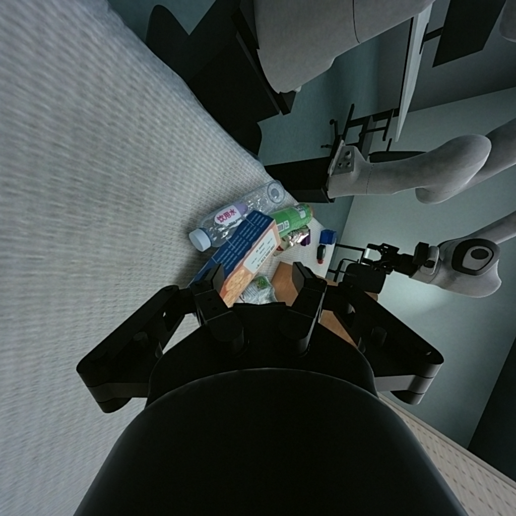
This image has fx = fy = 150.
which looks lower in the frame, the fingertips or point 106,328 Point 106,328.
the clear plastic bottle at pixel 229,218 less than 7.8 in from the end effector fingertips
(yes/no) Yes.
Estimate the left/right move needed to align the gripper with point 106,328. 20.8 cm left.
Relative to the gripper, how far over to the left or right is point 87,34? 15.8 cm left.
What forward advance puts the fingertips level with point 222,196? 17.5 cm.
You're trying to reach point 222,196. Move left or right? Left.
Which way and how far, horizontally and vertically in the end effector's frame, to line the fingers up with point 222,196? 6.6 cm left and 7.5 cm up.
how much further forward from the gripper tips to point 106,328 2.4 cm.
